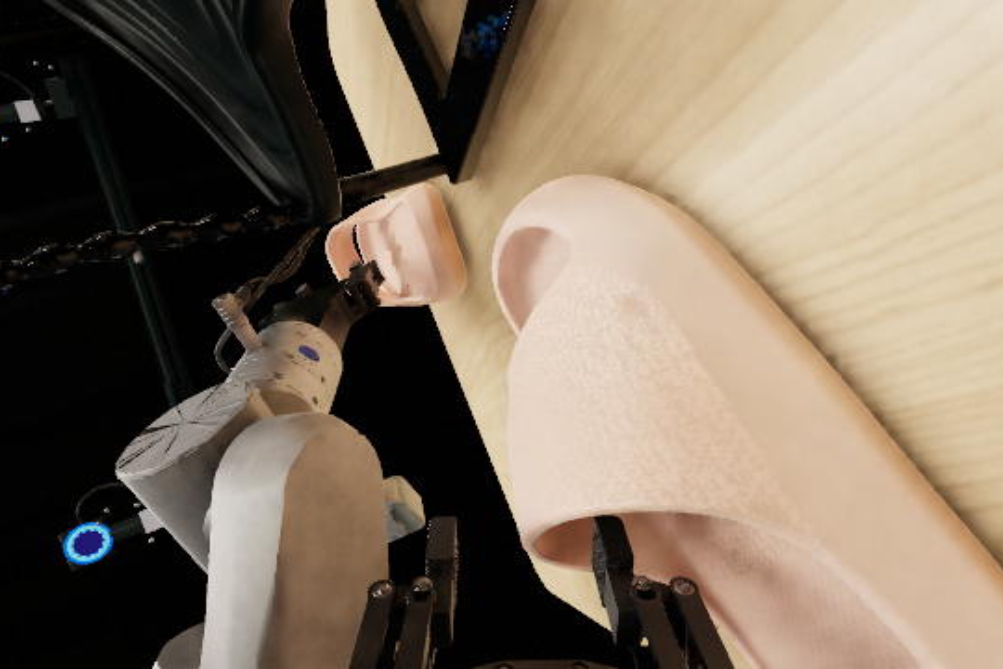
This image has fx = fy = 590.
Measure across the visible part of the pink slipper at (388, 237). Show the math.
Actual size ≈ 10.8 cm
Edge pixels: (375, 200), (412, 306)
Size in pixels = √((412 − 375)² + (306 − 200)²) = 112 px
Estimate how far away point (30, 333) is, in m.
1.200
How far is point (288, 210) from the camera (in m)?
0.321
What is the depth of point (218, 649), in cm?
19.2
